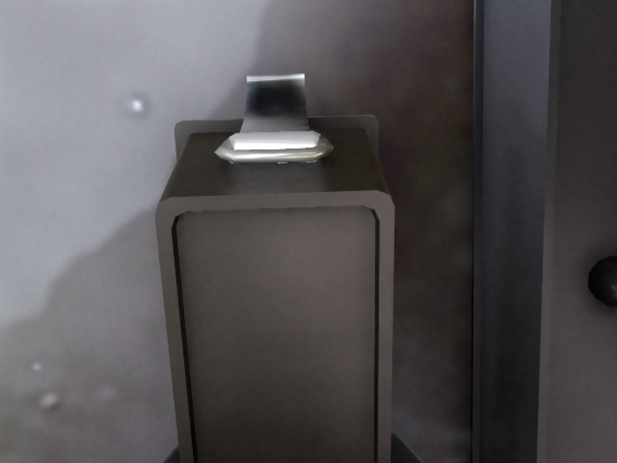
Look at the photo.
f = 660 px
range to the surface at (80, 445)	15.7cm
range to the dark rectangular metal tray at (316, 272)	7.8cm
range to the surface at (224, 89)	14.2cm
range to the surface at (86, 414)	15.6cm
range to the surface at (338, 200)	7.4cm
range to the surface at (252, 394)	8.3cm
